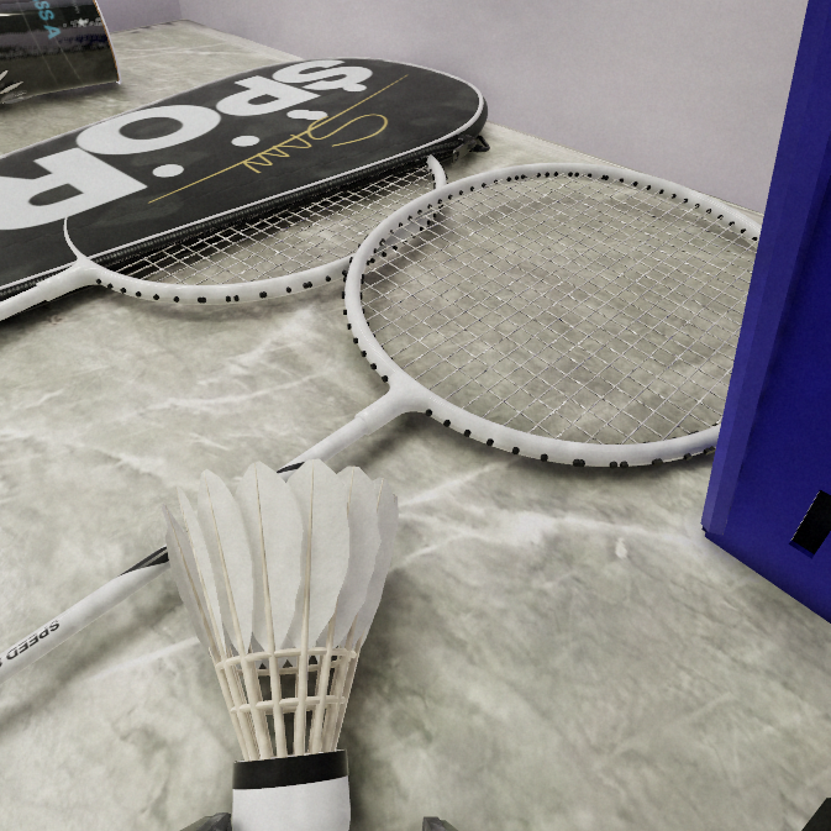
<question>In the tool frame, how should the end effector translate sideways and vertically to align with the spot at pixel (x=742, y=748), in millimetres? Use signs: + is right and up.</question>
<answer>[+108, -13]</answer>
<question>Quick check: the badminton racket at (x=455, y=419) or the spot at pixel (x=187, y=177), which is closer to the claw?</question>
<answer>badminton racket at (x=455, y=419)</answer>
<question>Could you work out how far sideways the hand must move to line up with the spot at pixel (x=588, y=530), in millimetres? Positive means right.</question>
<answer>+87</answer>
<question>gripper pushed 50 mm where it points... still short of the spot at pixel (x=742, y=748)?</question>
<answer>No</answer>
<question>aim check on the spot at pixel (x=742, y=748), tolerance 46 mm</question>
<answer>No</answer>
